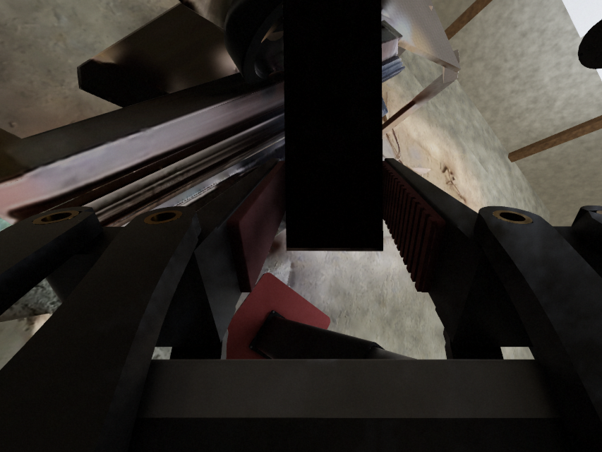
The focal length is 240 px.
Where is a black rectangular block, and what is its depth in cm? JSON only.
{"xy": [320, 164], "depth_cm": 11.2}
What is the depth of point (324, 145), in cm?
11.2
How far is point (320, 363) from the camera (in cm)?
2.4
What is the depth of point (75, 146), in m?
0.141
